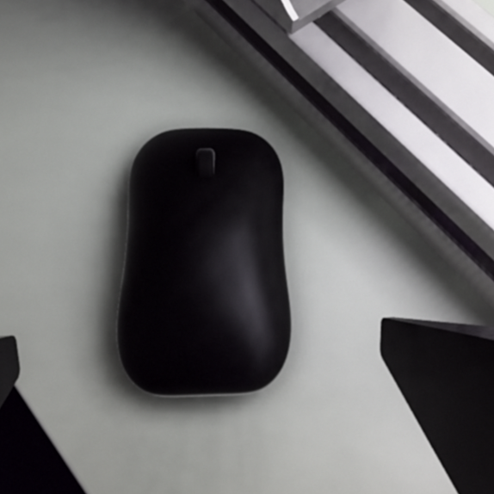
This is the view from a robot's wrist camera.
the computer mouse grasp width: 59 mm.
the computer mouse distance from lens: 158 mm.
